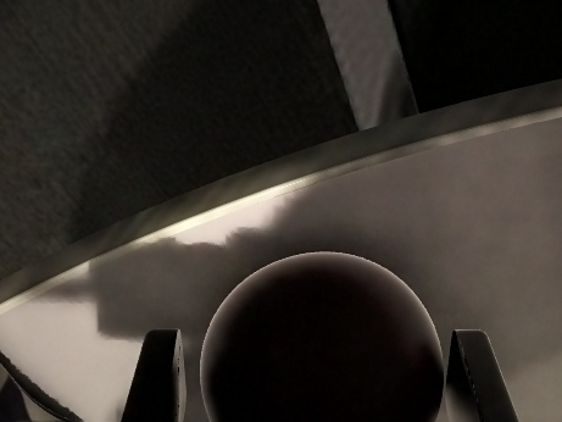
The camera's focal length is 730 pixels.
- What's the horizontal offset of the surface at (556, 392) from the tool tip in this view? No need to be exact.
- My estimate is 7 cm to the right.
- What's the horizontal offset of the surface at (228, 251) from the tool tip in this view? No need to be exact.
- My estimate is 2 cm to the left.
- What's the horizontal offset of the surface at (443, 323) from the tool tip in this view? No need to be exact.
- My estimate is 3 cm to the right.
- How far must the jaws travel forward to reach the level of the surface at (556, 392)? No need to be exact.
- 2 cm from the fingertips.
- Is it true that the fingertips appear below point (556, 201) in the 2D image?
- Yes.
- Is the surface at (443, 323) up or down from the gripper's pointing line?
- Move down.
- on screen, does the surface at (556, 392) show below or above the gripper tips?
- The surface at (556, 392) appears below the gripper tips in the photo.
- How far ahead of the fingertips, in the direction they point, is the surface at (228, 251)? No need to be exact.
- Approximately 2 cm.
